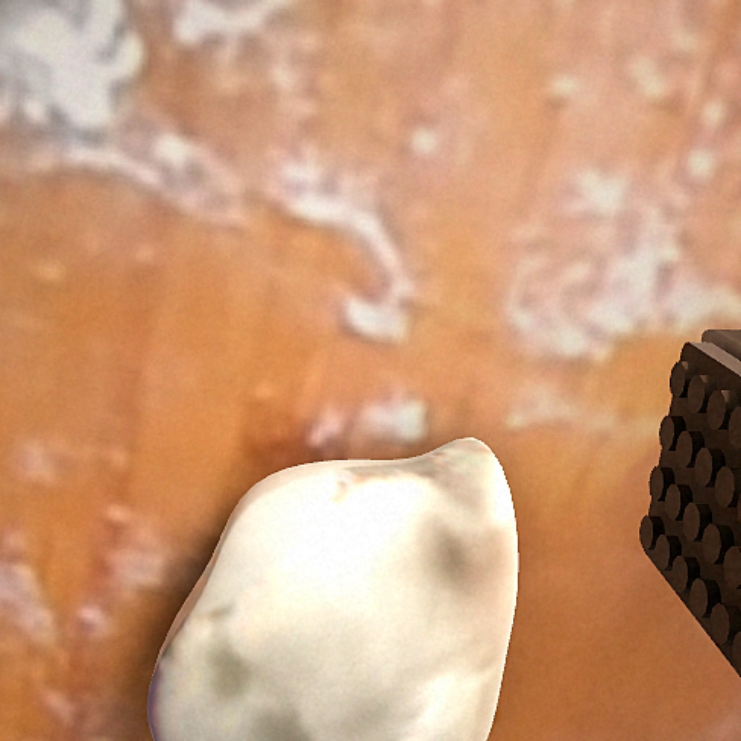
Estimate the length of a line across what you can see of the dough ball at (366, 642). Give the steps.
Actual span ≈ 6.0 cm
Edges: (152, 677), (513, 618)
Span in the image = √((513 − 152)² + (677 − 618)²) = 366 px
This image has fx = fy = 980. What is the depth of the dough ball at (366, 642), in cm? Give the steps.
Distance = focal length × actual span ÷ span in the image = 980 × 6.0 ÷ 366 = 16.1 cm
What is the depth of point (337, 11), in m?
0.147
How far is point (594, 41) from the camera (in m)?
0.148
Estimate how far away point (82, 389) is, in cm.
17.0
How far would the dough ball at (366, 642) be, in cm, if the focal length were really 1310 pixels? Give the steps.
Distance = focal length × actual span ÷ span in the image = 1310 × 6.0 ÷ 366 = 21.5 cm
